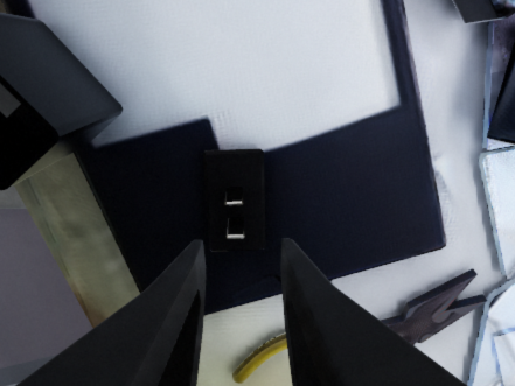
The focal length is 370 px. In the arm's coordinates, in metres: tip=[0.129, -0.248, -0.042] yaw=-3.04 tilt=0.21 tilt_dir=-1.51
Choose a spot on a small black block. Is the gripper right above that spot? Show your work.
Small black block: pixel (239, 172)
Where the gripper would land: (242, 213)
Error right in the image ~ 0.000 m
Error up in the image ~ 0.018 m
Image right, in the arm's axes = (cos(yaw), sin(yaw)) = (cos(-3.04), sin(-3.04)) = (-0.995, -0.101)
Image up, in the arm's axes = (-sin(yaw), cos(yaw)) = (0.101, -0.995)
Move = error right * image right + error up * image up = 0.000 * (-0.995, -0.101) + 0.018 * (0.101, -0.995) = (0.002, -0.018) m
Goal = tip + move = (0.129, -0.248) + (0.002, -0.018) = (0.131, -0.266) m
Length of the move = sqrt(0.002**2 + (-0.018)**2) = 0.018 m
Lined up (within 0.02 m)? 0.018 < 0.02, so yes
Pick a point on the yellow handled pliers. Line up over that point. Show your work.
Yellow handled pliers: pixel (430, 317)
Where the gripper would land: (242, 213)
Error right in the image ~ 0.085 m
Error up in the image ~ -0.056 m
Image right, in the arm's axes = (cos(yaw), sin(yaw)) = (cos(-3.04), sin(-3.04)) = (-0.995, -0.101)
Image up, in the arm's axes = (-sin(yaw), cos(yaw)) = (0.101, -0.995)
Move = error right * image right + error up * image up = 0.085 * (-0.995, -0.101) + (-0.056) * (0.101, -0.995) = (-0.090, 0.047) m
Goal = tip + move = (0.129, -0.248) + (-0.090, 0.047) = (0.039, -0.201) m
Length of the move = sqrt((-0.090)**2 + 0.047**2) = 0.102 m
Already lined up (within 0.02 m)? 0.102 >= 0.02, so no
